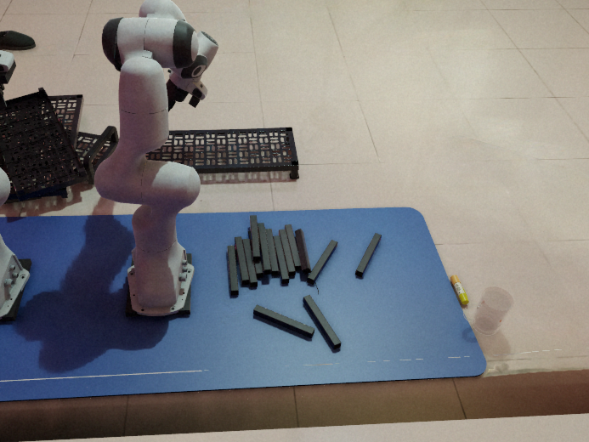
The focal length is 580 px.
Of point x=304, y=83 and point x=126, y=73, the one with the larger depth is point x=304, y=83.
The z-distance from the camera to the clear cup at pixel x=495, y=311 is 1.49 m.
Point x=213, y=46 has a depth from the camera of 1.72 m.
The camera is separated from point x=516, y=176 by 2.06 m.
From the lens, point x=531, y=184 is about 2.03 m away.
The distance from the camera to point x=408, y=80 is 2.47 m.
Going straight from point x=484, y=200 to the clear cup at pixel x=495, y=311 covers 0.57 m.
